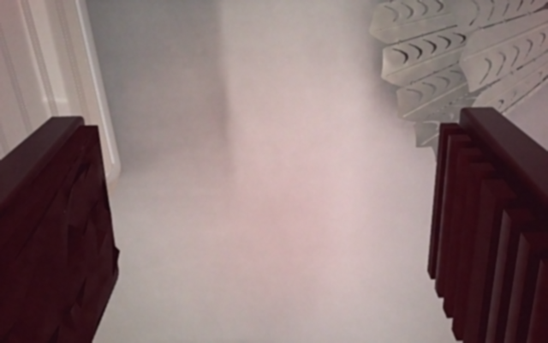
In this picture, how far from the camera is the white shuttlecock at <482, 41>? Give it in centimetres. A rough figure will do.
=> 13 centimetres
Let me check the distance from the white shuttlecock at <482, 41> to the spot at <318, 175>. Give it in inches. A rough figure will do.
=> 4 inches
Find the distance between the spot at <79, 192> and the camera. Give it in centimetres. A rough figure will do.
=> 7 centimetres
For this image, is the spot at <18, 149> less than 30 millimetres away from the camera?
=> No
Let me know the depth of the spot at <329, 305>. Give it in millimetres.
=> 254 millimetres
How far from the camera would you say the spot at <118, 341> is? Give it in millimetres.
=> 273 millimetres
